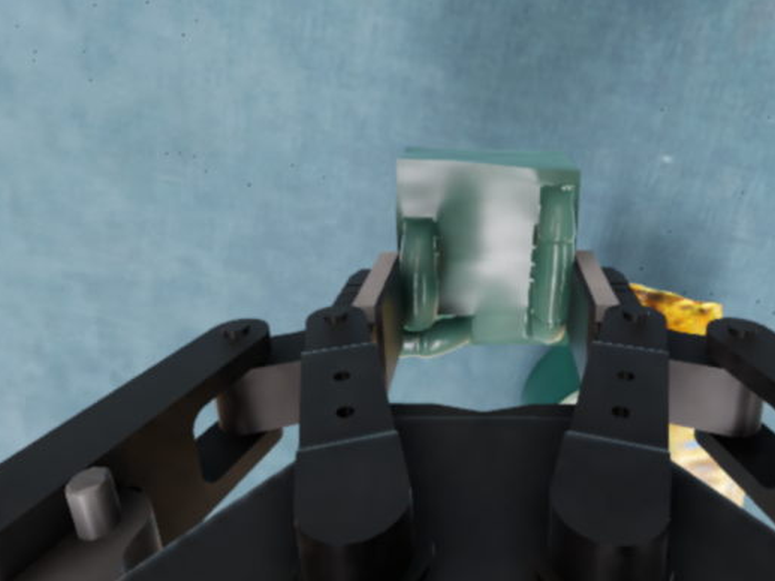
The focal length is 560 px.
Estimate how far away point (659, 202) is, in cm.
26.7
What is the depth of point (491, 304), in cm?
15.8
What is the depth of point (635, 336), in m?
0.104
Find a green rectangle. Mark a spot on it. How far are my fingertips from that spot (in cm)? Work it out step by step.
Where the fingertips would meet: at (486, 290), depth ≈ 15.3 cm
Green rectangle: at (455, 283), depth ≈ 15.6 cm
Forward = object depth − fingertip depth = 15.6 − 15.3 = 0.3 cm
Right of the fingertips ≈ -0.8 cm
Down from the fingertips ≈ -0.2 cm
Distance = √(forward² + right² + down²) = √(0.3² + (-0.8)² + (-0.2)²) = 0.9 cm
